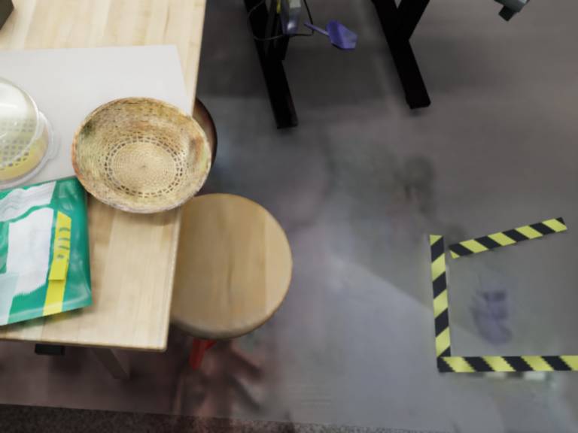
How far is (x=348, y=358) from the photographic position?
1.97 m

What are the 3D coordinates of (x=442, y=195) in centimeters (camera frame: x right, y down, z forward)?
(54.7, -7.4, 223.6)

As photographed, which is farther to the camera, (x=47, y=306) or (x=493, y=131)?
(x=493, y=131)

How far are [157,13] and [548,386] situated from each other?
1672 millimetres

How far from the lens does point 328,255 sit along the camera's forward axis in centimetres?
208.4

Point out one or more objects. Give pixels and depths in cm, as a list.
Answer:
- wicker basket (83, 165): 103.2 cm

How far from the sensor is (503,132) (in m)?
2.38

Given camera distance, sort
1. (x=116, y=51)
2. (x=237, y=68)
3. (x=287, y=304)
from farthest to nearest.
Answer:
1. (x=237, y=68)
2. (x=287, y=304)
3. (x=116, y=51)

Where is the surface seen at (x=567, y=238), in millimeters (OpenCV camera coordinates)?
(1003, 80, 2253)

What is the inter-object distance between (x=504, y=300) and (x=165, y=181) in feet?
4.76

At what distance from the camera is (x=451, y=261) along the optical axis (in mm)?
2149

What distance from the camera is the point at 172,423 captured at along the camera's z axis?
5.978 ft

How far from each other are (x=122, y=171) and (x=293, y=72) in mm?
1367

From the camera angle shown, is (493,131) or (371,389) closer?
(371,389)

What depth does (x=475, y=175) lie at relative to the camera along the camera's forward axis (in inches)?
90.10

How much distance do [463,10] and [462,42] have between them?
16.4 cm

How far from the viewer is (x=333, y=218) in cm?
213.7

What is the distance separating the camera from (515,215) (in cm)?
225.4
